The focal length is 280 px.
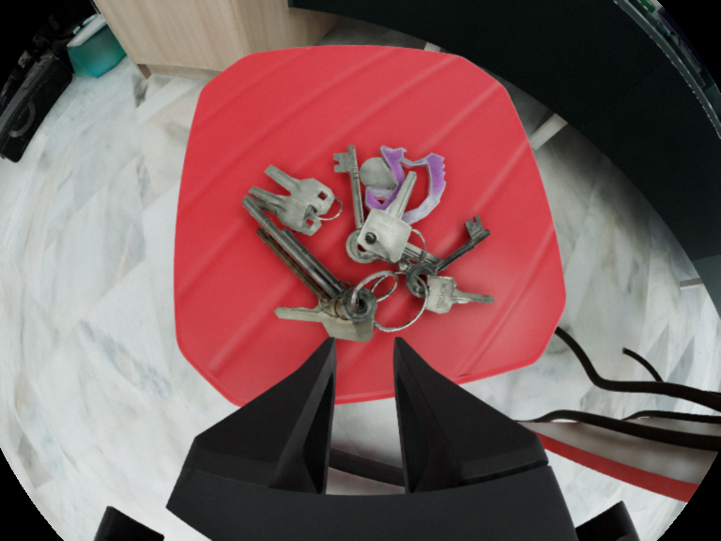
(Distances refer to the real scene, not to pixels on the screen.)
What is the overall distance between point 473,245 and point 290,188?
11.4cm

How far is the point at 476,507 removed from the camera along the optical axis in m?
0.030

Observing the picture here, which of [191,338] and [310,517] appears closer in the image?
[310,517]

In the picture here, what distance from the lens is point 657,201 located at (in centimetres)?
46.3

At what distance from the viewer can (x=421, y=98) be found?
18.1 centimetres

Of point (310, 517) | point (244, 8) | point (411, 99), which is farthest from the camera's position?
point (244, 8)

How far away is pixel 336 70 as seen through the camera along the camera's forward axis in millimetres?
179

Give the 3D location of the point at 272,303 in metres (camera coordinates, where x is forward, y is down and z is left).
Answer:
(0.150, 0.019, 0.049)

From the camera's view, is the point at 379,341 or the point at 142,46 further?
the point at 142,46

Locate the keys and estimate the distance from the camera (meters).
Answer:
(346, 316), 0.140 meters

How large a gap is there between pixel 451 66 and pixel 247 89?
0.176 m

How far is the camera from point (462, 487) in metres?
0.033

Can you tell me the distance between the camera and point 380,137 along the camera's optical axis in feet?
0.563

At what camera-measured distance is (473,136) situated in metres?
0.180

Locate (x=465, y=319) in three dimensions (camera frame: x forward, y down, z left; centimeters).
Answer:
(15.8, 3.0, -6.3)

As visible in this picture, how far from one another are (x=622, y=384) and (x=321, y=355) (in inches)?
22.53

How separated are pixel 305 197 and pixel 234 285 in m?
0.066

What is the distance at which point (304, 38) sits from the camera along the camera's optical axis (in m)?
0.633
